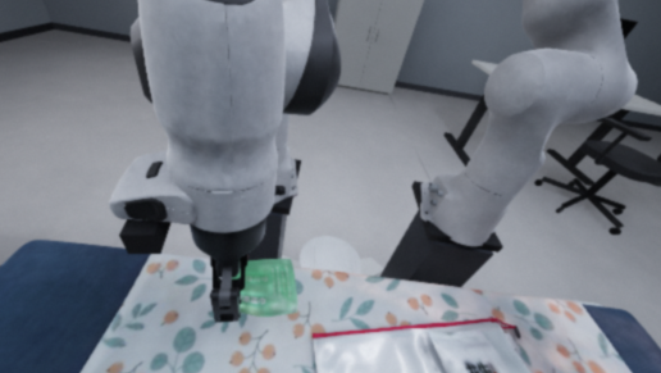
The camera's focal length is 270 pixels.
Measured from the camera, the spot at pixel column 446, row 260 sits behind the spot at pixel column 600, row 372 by 19.4 centimeters.
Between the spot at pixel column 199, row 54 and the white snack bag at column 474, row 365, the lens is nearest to the spot at pixel column 199, row 54.
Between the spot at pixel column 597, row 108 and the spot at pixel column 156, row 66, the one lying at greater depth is the spot at pixel column 597, row 108.
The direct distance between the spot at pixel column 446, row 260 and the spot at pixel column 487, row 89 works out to 40.0 centimeters.
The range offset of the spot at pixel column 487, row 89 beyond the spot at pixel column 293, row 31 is 23.3 centimeters.
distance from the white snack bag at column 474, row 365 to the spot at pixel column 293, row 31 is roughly 49.7 centimeters
